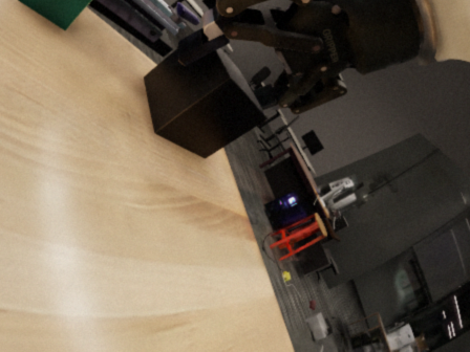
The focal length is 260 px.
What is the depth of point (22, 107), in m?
0.09
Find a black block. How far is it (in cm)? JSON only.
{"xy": [203, 125], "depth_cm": 19.3}
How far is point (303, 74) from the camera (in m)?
0.20
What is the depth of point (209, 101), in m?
0.17
